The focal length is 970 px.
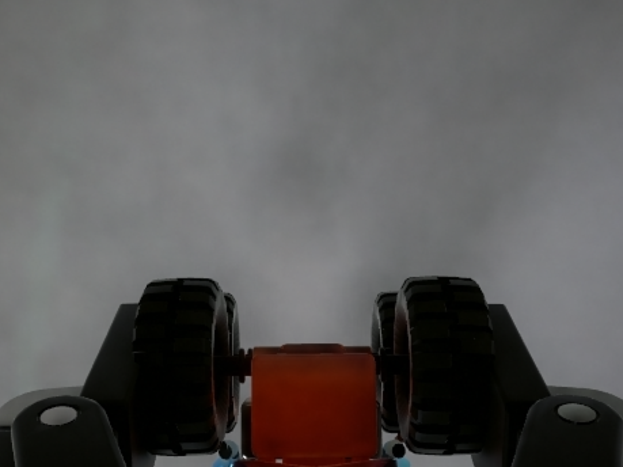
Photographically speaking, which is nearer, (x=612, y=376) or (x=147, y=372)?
(x=147, y=372)

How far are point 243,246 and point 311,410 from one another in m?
0.09

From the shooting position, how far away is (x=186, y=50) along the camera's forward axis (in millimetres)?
221

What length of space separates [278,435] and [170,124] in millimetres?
101

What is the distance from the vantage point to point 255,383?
145 millimetres

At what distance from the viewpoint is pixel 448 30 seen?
220 mm

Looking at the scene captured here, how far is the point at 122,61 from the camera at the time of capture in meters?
0.22

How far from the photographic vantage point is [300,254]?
23.0 cm

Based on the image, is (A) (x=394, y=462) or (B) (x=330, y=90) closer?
(A) (x=394, y=462)

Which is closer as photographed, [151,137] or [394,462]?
[394,462]

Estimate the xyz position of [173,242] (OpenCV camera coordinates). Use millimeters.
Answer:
(-33, 2, 229)

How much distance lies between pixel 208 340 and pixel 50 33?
4.31 inches

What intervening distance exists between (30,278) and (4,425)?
0.347 ft

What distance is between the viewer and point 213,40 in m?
0.22

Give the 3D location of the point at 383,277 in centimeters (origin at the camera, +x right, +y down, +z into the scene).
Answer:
(1.7, 1.0, 23.1)

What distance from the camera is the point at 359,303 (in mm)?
232

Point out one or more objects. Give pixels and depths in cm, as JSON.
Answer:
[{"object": "purple toy car", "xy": [360, 386], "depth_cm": 14.6}]

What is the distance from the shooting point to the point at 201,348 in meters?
0.14
